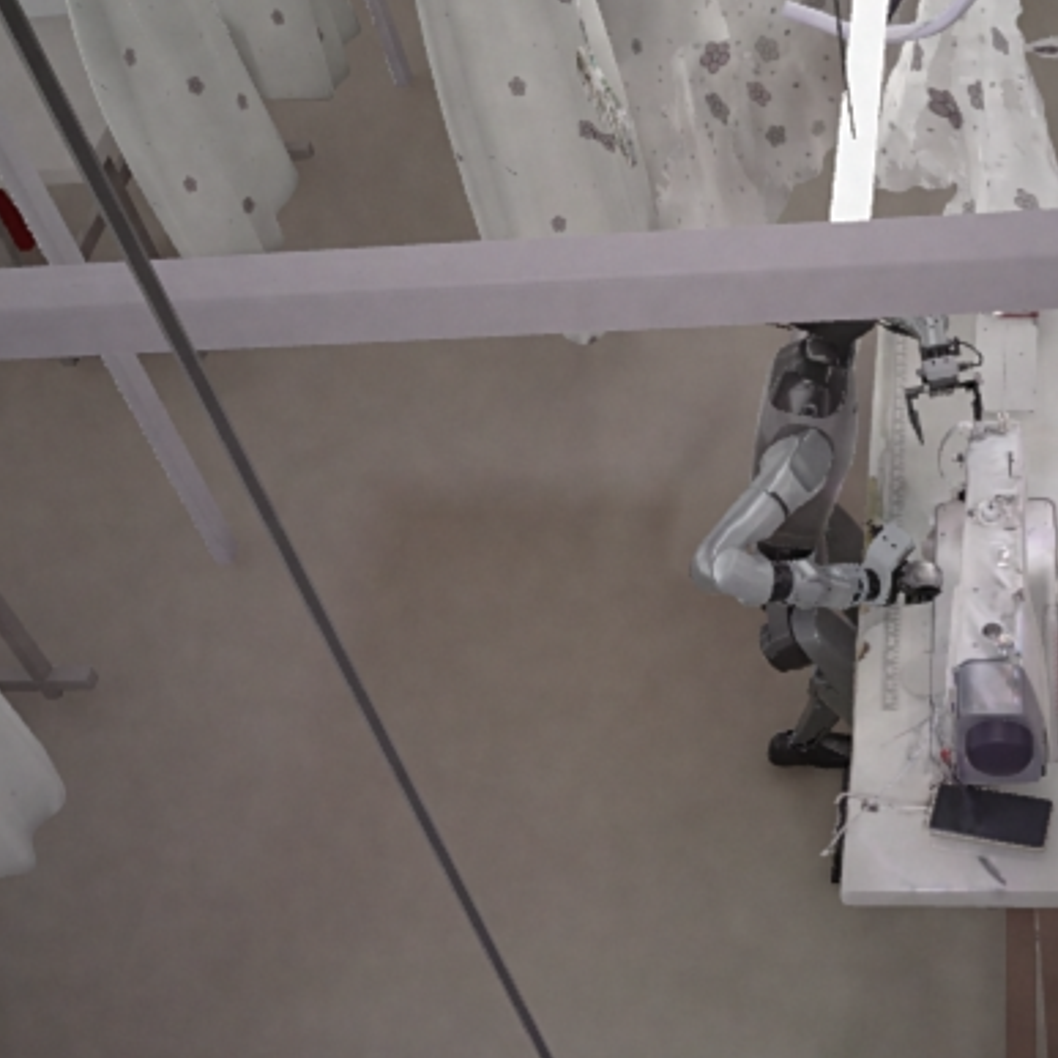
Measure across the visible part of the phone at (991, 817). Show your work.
Actual size ≈ 15.6 cm
Opposite edges: (932, 807), (1049, 827)
Size in the image = √((1049 − 932)² + (827 − 807)²) = 119 px
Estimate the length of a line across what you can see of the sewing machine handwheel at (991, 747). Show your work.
Actual size ≈ 8.4 cm
Opposite edges: (965, 747), (1033, 747)
Size in the image = 1033 − 965 = 68 px
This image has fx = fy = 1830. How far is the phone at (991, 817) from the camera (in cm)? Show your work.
Depth = focal length × actual size / size in the image = 1830 × 15.6 / 119 = 239.9 cm
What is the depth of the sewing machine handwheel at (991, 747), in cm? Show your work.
Depth = focal length × actual size / size in the image = 1830 × 8.4 / 68 = 226.1 cm
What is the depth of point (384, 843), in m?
3.513
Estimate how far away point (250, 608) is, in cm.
398.6
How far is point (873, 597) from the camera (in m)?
2.595
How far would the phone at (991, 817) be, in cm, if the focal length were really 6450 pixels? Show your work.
Depth = focal length × actual size / size in the image = 6450 × 15.6 / 119 = 845.5 cm
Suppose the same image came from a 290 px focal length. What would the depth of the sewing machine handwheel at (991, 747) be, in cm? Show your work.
Depth = focal length × actual size / size in the image = 290 × 8.4 / 68 = 35.8 cm
